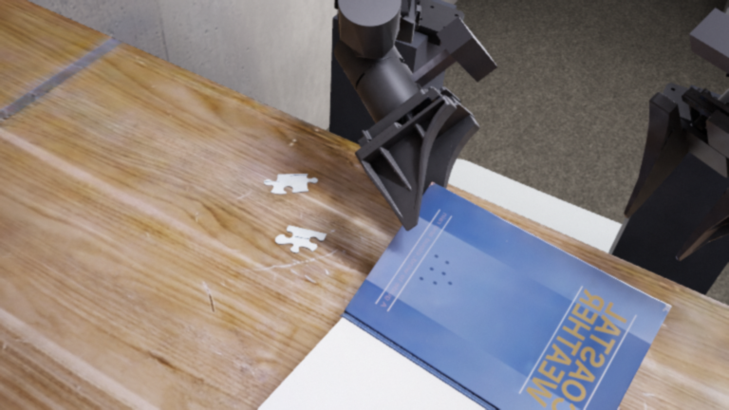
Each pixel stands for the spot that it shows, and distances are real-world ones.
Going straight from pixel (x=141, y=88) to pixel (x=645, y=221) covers 71.0 cm.
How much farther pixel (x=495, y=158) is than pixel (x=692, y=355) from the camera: 147.2 cm.
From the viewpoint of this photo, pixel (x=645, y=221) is 98.6 cm away.
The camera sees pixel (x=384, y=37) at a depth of 63.7 cm.
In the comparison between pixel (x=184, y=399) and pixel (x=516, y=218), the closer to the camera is pixel (x=184, y=399).
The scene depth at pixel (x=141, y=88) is 89.4 cm.
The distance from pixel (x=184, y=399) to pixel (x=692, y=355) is 47.4 cm.
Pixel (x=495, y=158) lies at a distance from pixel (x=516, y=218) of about 139.1 cm.
